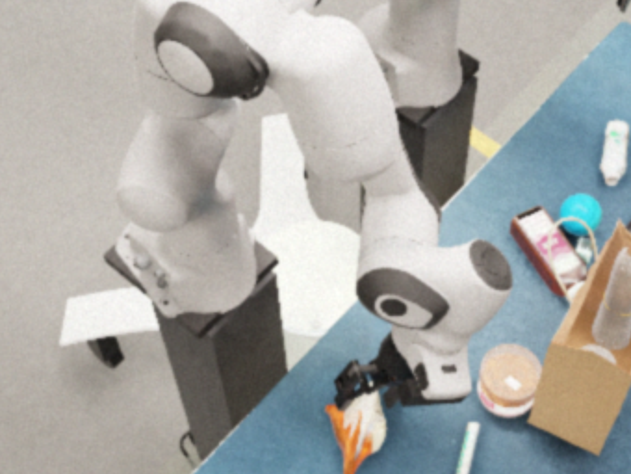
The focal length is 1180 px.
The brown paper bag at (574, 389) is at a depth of 151 cm.
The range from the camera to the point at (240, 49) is 112 cm.
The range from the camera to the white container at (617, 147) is 184 cm.
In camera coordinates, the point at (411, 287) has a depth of 136 cm.
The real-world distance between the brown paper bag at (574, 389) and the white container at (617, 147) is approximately 49 cm.
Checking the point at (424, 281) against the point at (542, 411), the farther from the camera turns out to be the point at (542, 411).
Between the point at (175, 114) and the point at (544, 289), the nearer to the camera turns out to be the point at (175, 114).
